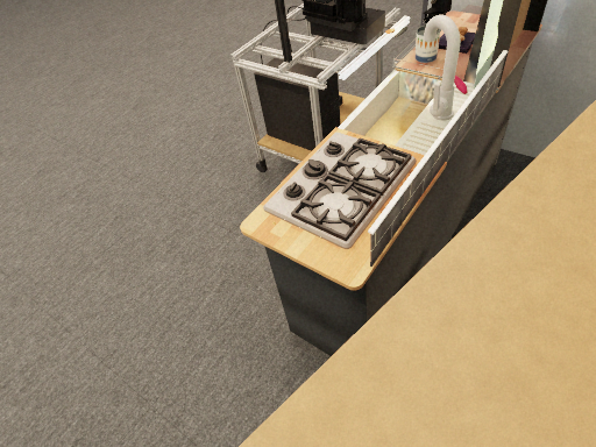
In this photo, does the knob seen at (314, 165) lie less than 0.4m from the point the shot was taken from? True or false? False
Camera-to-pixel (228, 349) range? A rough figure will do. 1.26m
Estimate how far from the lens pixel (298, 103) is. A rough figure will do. 1.42m
